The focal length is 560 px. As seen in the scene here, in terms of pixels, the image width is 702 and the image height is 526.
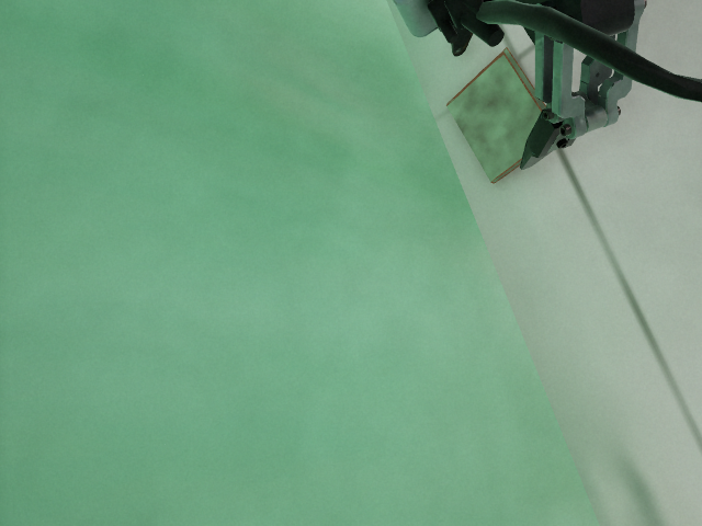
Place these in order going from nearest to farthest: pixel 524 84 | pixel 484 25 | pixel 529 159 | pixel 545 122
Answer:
pixel 484 25, pixel 545 122, pixel 529 159, pixel 524 84

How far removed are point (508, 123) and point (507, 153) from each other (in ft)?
0.06

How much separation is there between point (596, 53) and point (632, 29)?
118mm

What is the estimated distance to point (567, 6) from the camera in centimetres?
22.0

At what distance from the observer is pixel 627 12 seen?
21.9cm

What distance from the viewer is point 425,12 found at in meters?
0.21

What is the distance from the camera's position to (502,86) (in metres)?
0.35

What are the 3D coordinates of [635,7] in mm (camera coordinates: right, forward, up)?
(113, 222, 102)

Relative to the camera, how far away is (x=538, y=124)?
0.906 feet

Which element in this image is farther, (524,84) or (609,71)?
(524,84)

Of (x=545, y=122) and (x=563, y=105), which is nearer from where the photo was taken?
(x=563, y=105)

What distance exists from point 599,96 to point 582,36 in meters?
0.13

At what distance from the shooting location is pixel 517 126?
1.114 ft

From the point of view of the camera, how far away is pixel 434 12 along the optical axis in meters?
0.20

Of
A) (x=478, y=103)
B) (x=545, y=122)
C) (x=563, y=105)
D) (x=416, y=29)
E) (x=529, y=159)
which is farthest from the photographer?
(x=478, y=103)

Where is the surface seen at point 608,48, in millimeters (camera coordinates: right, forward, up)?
(62, 134, 51)

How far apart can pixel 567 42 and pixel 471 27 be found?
63 millimetres

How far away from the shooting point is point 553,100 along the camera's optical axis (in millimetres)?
242

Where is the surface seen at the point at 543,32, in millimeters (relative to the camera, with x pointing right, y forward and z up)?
(52, 151, 62)

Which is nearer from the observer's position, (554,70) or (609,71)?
(554,70)

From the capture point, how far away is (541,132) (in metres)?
0.28

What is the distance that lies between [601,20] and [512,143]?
126 millimetres

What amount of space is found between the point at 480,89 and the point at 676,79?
0.23 meters
